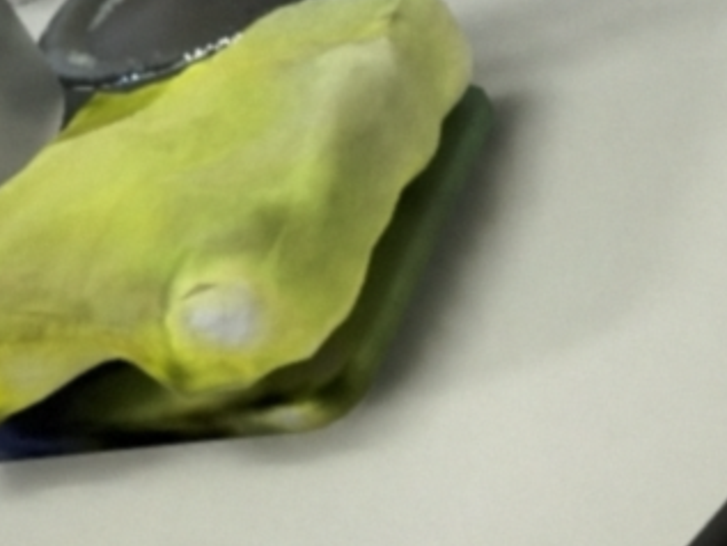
(1) Which is further into the scene, the yellow-green sponge at x=356, y=141 or the shiny metal lid at x=138, y=8?
Solution: the shiny metal lid
(2) camera to the spot at pixel x=395, y=306 distance pls
Solution: roughly 153 mm
(3) Check the photo: how much farther is the spot at pixel x=546, y=168 than the spot at pixel x=510, y=434?
Solution: roughly 33 mm
(4) Compute the depth of the spot at pixel x=627, y=501 in camera coordinates.
Solution: roughly 119 mm
(5) From where this photo was taken, how far away is the spot at pixel x=207, y=131?
Solution: roughly 163 mm
(6) Is the spot at pixel x=379, y=372 at a shallower depth than the spot at pixel x=558, y=51? True or false?
Solution: true
